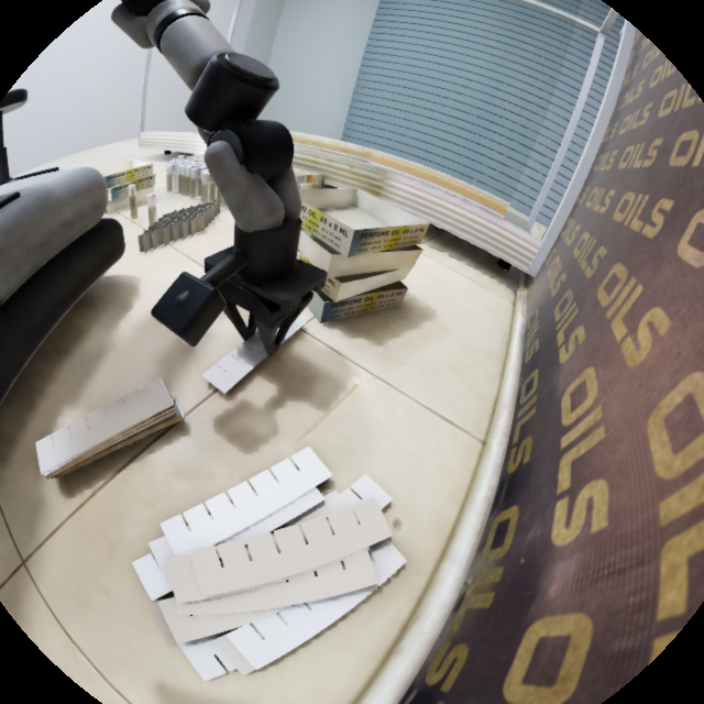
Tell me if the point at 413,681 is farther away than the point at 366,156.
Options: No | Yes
No

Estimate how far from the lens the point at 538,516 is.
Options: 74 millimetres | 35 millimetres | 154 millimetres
154 millimetres

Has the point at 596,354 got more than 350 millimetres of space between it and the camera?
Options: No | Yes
No

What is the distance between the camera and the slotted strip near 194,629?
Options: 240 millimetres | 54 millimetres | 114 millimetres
114 millimetres

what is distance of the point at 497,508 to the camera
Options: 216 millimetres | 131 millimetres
216 millimetres

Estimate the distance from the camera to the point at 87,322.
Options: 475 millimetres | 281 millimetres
281 millimetres

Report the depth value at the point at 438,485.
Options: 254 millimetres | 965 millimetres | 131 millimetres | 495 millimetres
254 millimetres

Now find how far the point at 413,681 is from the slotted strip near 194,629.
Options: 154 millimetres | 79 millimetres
154 millimetres

